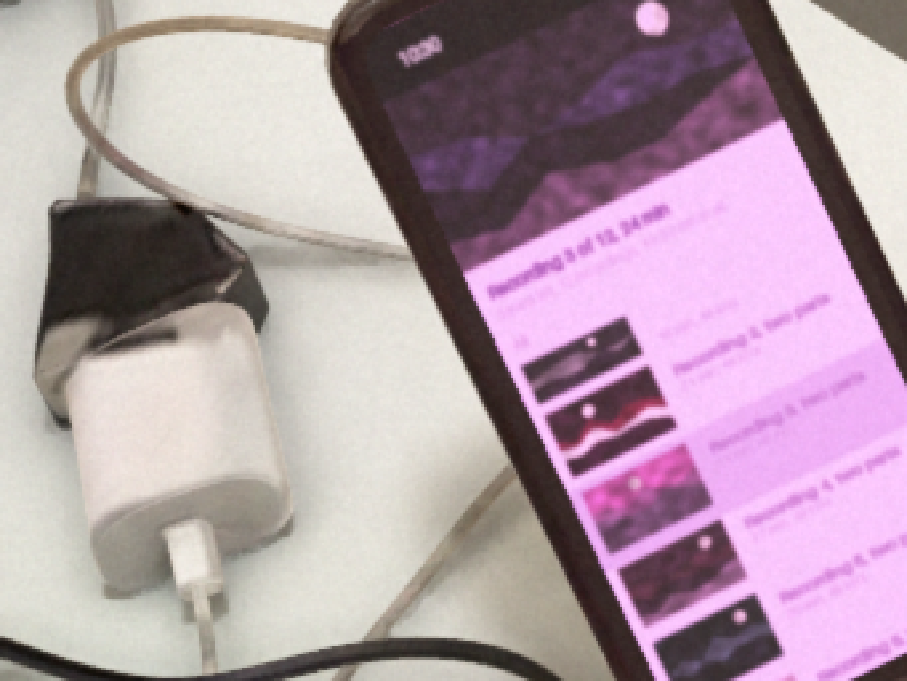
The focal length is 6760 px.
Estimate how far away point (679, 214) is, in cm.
126.4
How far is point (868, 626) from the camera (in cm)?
128.7
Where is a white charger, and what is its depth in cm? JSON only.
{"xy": [182, 474], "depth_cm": 140.0}
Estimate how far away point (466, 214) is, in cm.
125.7
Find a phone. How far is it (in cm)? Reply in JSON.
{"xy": [692, 458], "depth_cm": 127.4}
